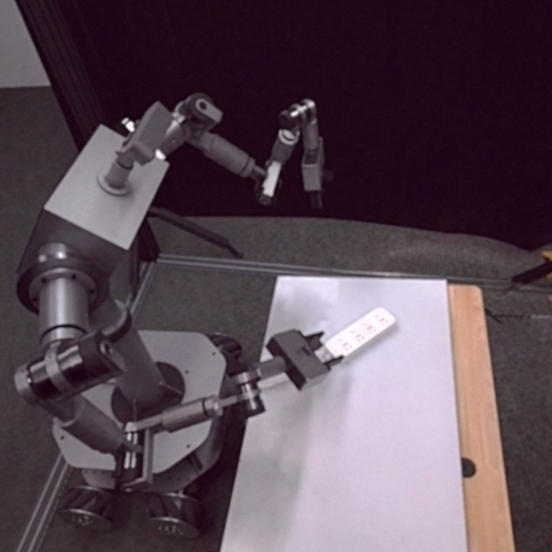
Checking point (5, 395) against the white power strip @ (368, 329), the one with less depth is the white power strip @ (368, 329).
Along the camera's viewing axis, point (173, 106) is 254 centimeters out.
The vector from point (249, 409) to the white power strip @ (368, 329) has a length of 46 centimeters.
In camera coordinates, point (359, 115) has a depth of 238 centimeters.
From the lens, point (478, 34) is about 200 centimeters away.
Point (249, 409) is at a depth of 110 centimeters.
The distance from the camera to point (402, 370) is 135 centimeters.
